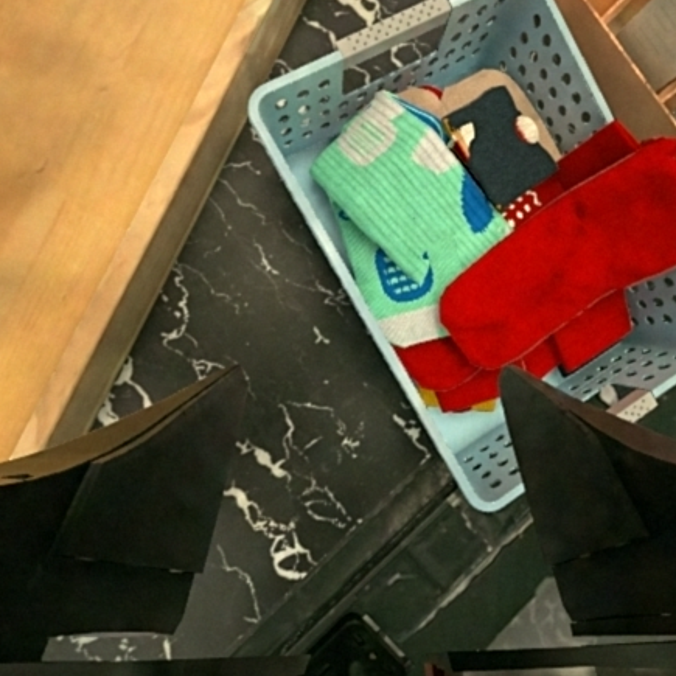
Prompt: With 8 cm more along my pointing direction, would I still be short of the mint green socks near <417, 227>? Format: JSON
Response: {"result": true}

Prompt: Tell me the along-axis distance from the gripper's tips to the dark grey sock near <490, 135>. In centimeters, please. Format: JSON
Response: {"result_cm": 19.7}

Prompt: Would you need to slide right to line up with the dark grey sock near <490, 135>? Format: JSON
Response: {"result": true}

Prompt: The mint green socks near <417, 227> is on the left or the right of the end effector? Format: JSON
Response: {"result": "right"}

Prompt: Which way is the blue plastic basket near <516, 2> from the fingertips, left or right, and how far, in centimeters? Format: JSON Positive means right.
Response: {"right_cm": 10.0}

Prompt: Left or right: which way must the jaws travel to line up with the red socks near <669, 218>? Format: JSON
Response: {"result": "right"}

